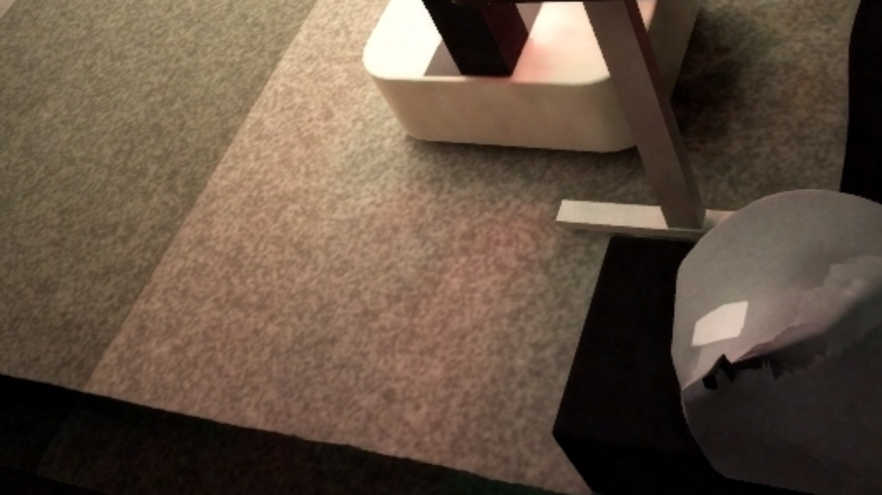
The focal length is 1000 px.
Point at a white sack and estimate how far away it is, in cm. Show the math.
Pixel: (778, 344)
Endpoints: (797, 491), (816, 189)
Size in the image = sqrt((816 - 797)**2 + (491 - 189)**2) = 303 px
Actual size ~ 48.2 cm
Depth = focal length * actual size / size in the image = 1000 * 48.2 / 303 = 159.1 cm
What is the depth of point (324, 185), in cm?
281.7
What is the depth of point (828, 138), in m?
2.347
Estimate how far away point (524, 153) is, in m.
2.641
